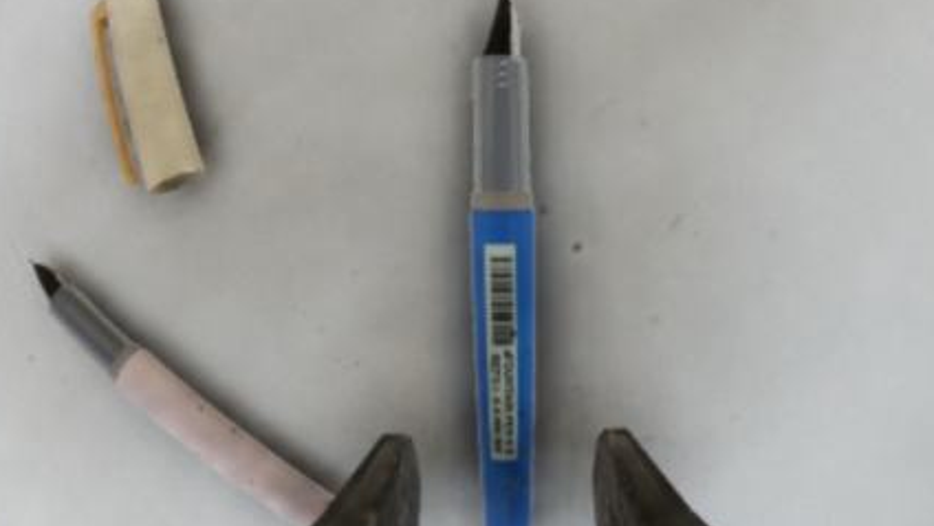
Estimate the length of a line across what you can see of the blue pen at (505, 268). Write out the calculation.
Actual size ≈ 1.2 cm
Endpoints: (471, 268), (535, 268)
Size in pixels = 535 - 471 = 64 px
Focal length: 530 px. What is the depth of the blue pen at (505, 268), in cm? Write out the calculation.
Depth = focal length * actual size / size in pixels = 530 * 1.2 / 64 = 9.9 cm
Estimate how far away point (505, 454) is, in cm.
10.2
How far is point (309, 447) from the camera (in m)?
0.115
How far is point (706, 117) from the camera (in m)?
0.102
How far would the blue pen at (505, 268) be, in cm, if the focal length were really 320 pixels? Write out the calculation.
Depth = focal length * actual size / size in pixels = 320 * 1.2 / 64 = 6.0 cm
